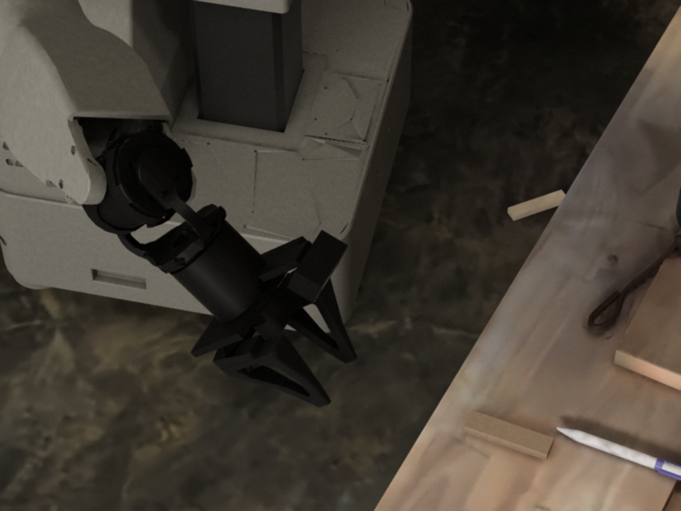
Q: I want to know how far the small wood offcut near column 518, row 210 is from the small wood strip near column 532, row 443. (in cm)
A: 131cm.
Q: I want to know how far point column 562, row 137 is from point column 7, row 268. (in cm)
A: 86cm.
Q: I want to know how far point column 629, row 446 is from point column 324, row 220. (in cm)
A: 102cm.
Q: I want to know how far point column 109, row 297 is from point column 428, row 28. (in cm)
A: 75cm.
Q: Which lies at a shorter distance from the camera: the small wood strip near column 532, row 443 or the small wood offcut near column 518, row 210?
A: The small wood strip.
